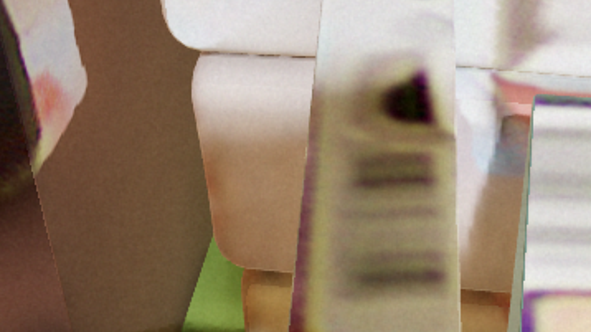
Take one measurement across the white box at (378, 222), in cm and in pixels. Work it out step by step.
Physical span ≈ 1.9 cm
Endpoints: (298, 222), (458, 222)
Apparent span = 458 − 298 = 160 px
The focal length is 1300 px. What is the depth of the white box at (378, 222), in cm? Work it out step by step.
Depth = focal length × physical span ÷ apparent span = 1300 × 1.9 ÷ 160 = 15.4 cm
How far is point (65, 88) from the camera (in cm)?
27.4
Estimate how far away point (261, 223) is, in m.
0.262
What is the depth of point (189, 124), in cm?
37.9
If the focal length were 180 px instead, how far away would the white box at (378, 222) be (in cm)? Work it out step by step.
Depth = focal length × physical span ÷ apparent span = 180 × 1.9 ÷ 160 = 2.1 cm
